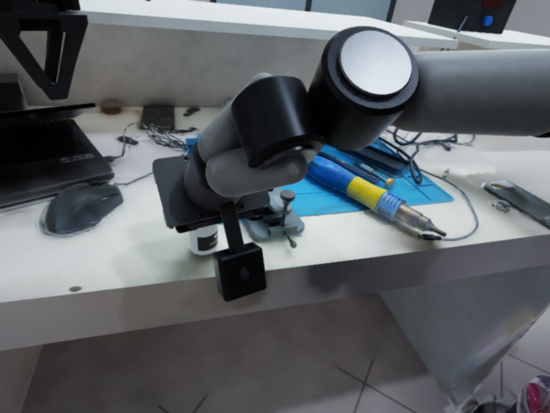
[request] distance from the black cable @ (109, 158) to the black computer mouse @ (80, 201)? Roughly is fine. Tell me briefly.
[reply] About 16 centimetres, straight-line.
[request] Compared to pixel (367, 79), how much farther from the lens is the black cable @ (109, 158)? Roughly is fine. Tell me briefly.
[reply] 37 centimetres.
[request] In terms of distance from the camera, does the black computer mouse @ (80, 201) exceed the dark grey phone @ (530, 206)? Write 1 for yes and 0 for no.
[reply] 0
[request] I'm checking: pixel (102, 198) further than 60 centimetres from the camera? Write 1 for yes and 0 for no.
[reply] 0
[request] How far back from the lens is the grey clamp holder @ (293, 223)? Roughly is fine. Answer in a sentence.
[reply] The camera is 45 centimetres from the grey clamp holder @ (293, 223).
[request] Work out whether pixel (339, 205) or pixel (239, 117) is the more distant one. Answer in a sentence.
[reply] Pixel (339, 205) is further away.
[request] Judging by depth only, is pixel (356, 206) nearer to the viewer than pixel (20, 58)? Write 1 for yes and 0 for no.
[reply] 0
[request] Estimate, in the real 3D scene, the distance from the grey clamp holder @ (293, 223) to the dark grey phone @ (530, 206). Roughly is fine. Tell me briefly.
[reply] approx 44 centimetres
